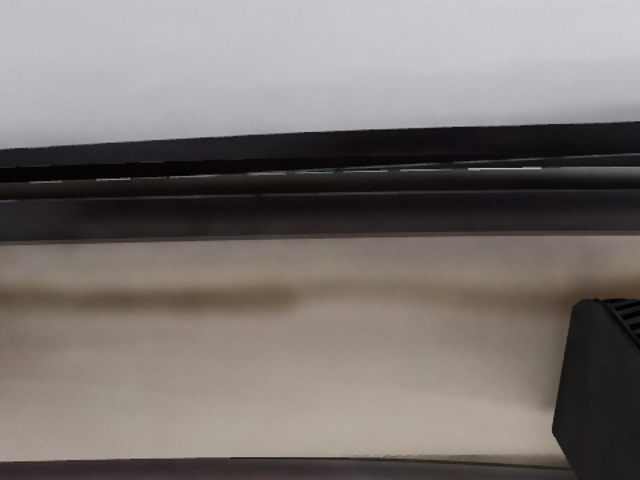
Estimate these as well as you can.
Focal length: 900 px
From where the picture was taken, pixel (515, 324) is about 14 cm away.
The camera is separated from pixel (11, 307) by 14 cm.
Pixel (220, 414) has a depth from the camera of 15 cm.
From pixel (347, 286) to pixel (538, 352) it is 3 cm.
